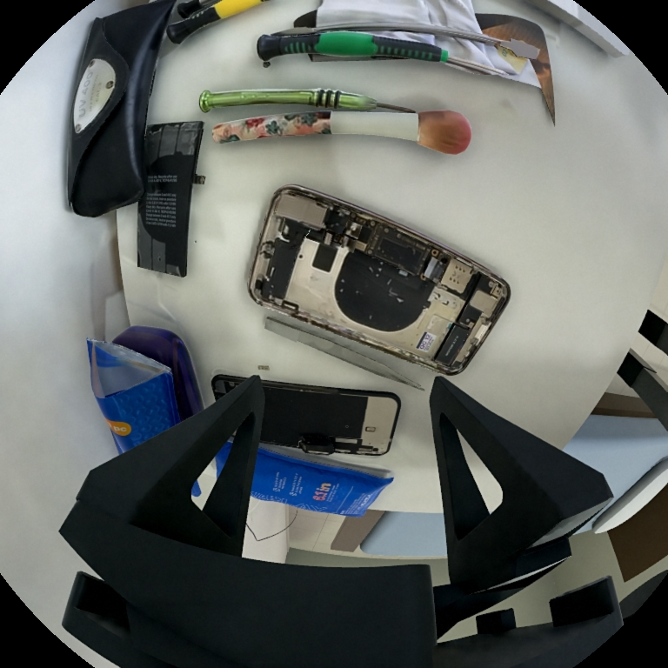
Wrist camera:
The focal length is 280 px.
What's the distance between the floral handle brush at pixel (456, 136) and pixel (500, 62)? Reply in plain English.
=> Best guess: 7.0 cm.
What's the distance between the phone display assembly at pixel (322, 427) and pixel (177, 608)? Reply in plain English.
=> Best guess: 19.7 cm.
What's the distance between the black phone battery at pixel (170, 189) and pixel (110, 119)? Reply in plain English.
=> Best guess: 6.7 cm.
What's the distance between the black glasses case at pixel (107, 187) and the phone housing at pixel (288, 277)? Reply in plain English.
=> Best guess: 13.9 cm.
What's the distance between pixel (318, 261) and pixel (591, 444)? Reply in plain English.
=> Best guess: 100.0 cm.
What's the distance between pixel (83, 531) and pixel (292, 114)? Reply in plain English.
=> Best guess: 16.8 cm.
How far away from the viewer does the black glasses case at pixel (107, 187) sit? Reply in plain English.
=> I'd estimate 12.3 cm.
